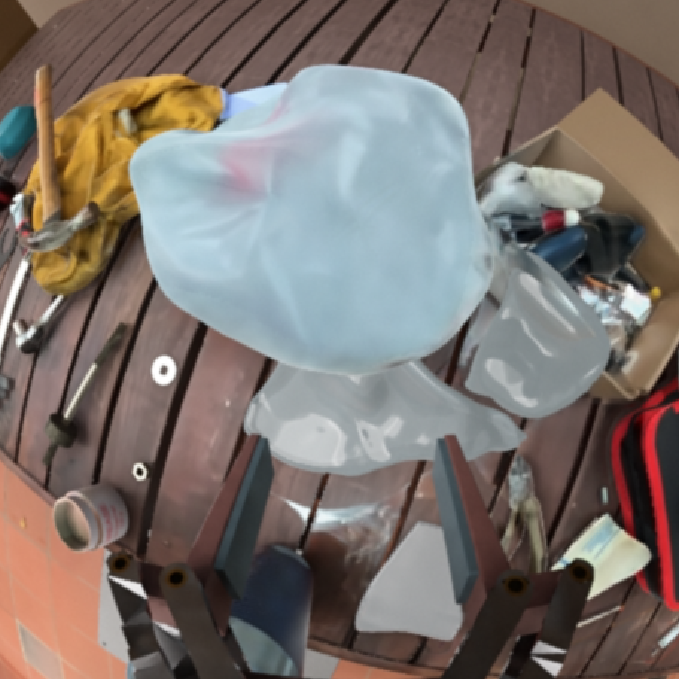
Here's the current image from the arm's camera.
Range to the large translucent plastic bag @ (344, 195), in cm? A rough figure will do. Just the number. 14
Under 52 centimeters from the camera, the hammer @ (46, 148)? Yes
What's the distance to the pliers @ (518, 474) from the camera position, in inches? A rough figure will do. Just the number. 10
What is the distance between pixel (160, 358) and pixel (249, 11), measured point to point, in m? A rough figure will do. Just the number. 0.54
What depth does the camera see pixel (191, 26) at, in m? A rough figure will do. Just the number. 0.40
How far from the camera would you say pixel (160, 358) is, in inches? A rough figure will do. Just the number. 12
